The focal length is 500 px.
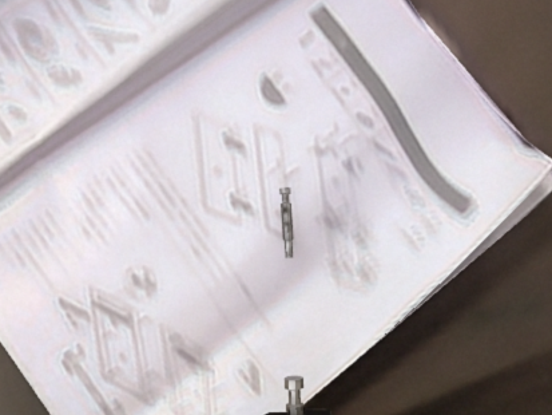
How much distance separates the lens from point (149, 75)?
285mm

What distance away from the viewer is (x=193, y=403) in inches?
10.59

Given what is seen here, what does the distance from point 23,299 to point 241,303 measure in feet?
0.38

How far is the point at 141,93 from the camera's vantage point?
28.4 centimetres

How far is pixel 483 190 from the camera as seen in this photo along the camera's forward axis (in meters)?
0.28

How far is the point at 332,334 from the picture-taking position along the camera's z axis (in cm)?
27.1

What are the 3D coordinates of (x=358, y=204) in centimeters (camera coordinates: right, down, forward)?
(4.6, -0.2, 27.8)

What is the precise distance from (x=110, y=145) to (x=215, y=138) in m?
0.06

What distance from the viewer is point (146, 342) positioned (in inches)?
10.72

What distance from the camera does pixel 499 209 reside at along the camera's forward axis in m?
0.28

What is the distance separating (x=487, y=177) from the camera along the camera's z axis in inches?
10.96

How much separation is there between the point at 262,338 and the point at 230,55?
157 mm

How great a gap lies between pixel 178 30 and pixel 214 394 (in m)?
0.20

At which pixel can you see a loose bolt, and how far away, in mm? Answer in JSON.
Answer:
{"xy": [288, 213], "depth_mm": 272}

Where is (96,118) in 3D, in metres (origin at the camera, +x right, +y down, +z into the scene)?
(-0.099, -0.049, 0.283)
